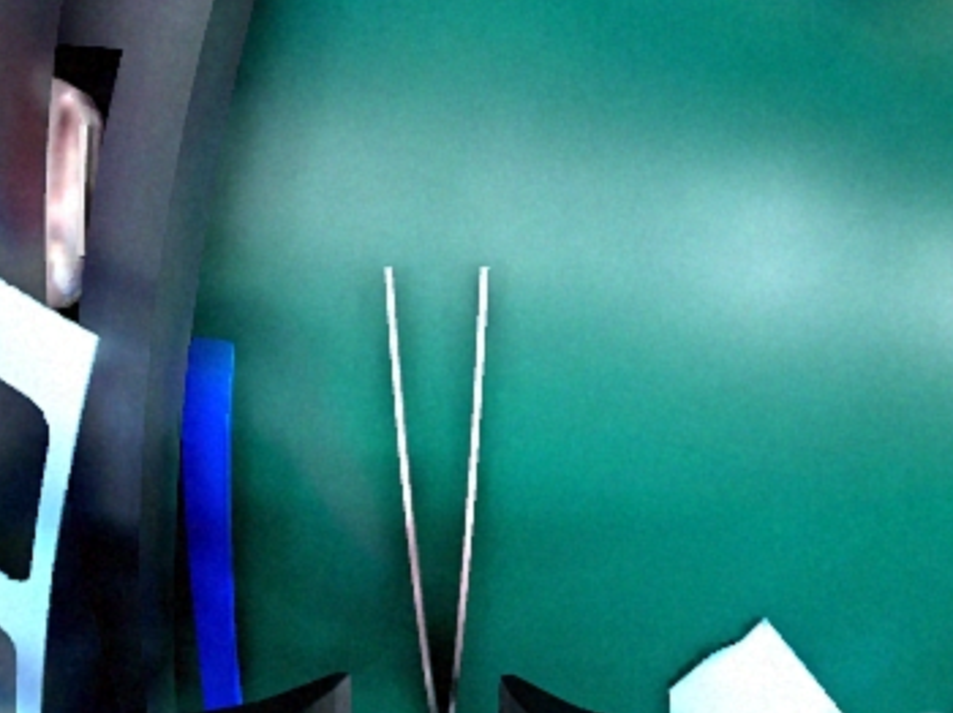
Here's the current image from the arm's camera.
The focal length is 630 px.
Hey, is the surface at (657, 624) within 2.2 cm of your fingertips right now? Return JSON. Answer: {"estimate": false}
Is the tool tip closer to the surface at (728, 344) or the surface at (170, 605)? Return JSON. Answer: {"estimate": "surface at (170, 605)"}
